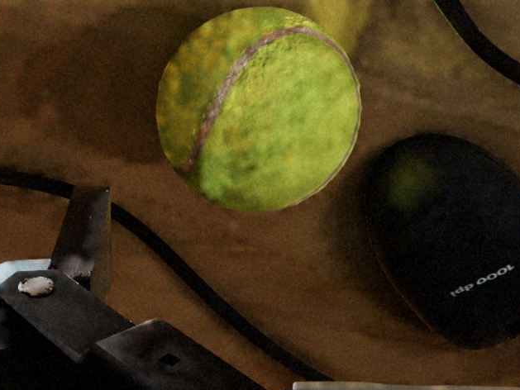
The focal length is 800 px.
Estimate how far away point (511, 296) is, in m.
0.300
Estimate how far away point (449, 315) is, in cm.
30.7
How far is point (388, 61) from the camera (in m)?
0.273
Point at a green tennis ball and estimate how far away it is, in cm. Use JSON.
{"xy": [264, 75], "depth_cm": 22.0}
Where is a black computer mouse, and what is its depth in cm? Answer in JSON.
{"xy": [469, 203], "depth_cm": 27.7}
